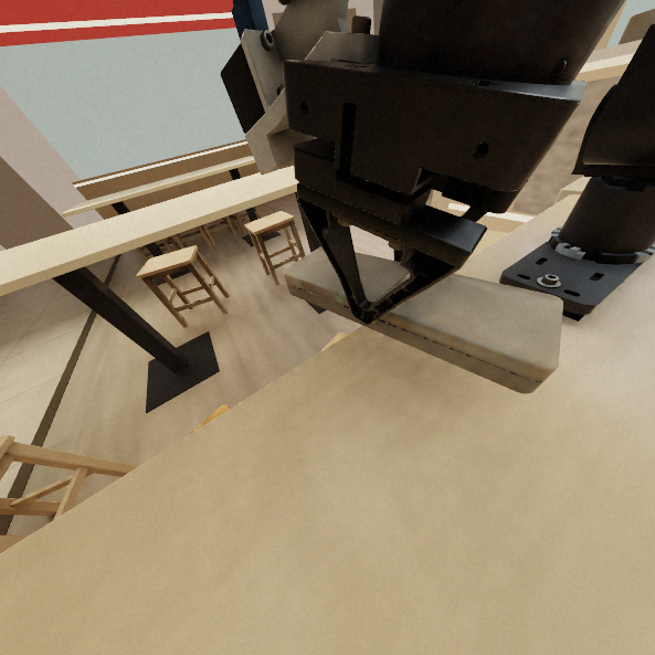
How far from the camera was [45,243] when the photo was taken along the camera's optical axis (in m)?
0.842

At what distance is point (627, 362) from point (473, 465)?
14.1 centimetres

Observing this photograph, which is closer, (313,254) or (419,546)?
(419,546)

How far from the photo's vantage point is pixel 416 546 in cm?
11.1

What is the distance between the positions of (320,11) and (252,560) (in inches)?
9.73

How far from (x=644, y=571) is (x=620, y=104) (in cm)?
26.1

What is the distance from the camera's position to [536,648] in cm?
8.6

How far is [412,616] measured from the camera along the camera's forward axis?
9.7 cm

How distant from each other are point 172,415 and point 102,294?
0.621 m

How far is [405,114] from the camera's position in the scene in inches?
1.57

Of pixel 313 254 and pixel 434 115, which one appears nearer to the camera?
pixel 434 115

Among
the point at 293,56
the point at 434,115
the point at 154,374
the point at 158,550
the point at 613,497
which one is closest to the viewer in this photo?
the point at 434,115

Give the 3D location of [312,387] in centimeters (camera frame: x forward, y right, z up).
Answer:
(18.3, -1.2, -4.9)

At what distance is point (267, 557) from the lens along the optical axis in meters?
0.120

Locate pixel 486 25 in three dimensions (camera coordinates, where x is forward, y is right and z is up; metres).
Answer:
(0.040, 0.033, 0.063)

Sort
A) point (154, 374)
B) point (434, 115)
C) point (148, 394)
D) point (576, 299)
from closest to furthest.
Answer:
point (434, 115), point (576, 299), point (148, 394), point (154, 374)

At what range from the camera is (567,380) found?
145 mm

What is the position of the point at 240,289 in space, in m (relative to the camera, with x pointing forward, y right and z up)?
(1.776, -0.723, 0.331)

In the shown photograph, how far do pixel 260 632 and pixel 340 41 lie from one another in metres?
0.229

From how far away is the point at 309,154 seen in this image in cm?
6.2

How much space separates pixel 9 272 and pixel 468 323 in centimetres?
114.3

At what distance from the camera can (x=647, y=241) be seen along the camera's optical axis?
0.539ft

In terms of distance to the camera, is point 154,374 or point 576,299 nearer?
point 576,299
